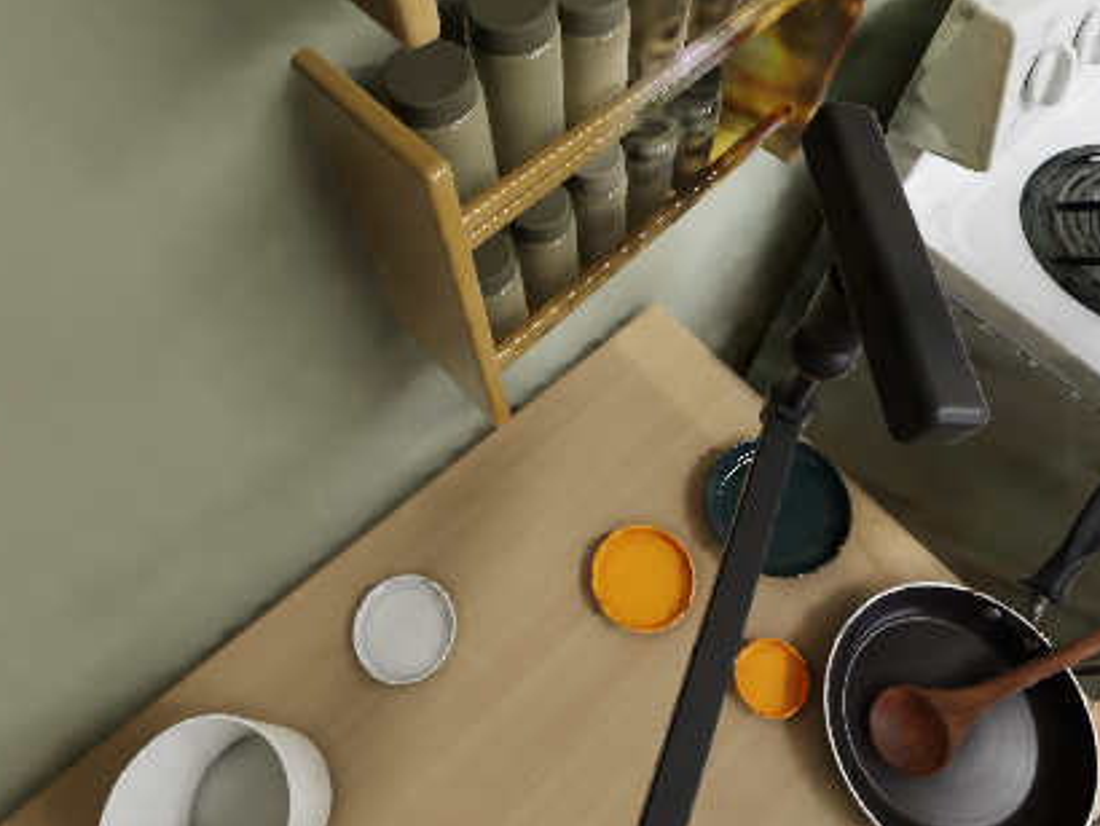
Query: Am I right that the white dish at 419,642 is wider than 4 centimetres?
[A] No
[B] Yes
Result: B
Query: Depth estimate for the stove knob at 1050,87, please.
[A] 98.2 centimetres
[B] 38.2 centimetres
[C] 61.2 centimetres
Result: C
